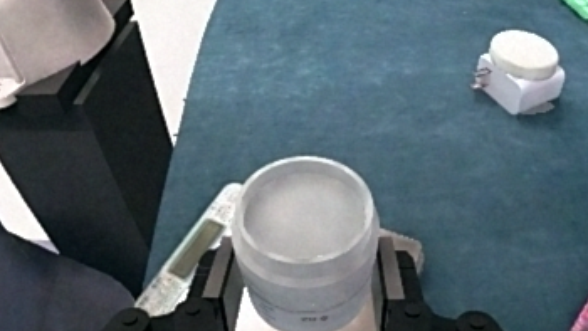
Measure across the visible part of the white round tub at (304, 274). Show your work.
Physical size ≈ 4.7 cm
Edge pixels: (237, 263), (379, 228)
Size in pixels = sqrt((379 - 237)^2 + (263 - 228)^2) = 146 px
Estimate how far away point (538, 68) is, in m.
0.335
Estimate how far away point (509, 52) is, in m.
0.346
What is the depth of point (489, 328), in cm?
12.9
